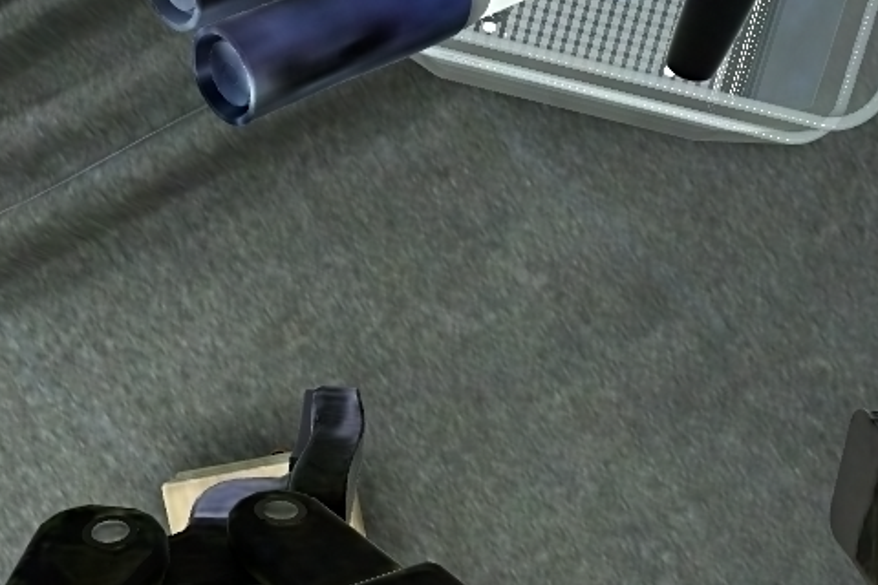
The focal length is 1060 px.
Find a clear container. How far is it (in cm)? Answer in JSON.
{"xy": [648, 106], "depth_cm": 21.7}
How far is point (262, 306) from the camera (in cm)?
31.1
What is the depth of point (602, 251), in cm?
29.9
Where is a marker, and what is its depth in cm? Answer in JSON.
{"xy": [293, 35], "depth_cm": 16.3}
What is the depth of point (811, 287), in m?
0.30
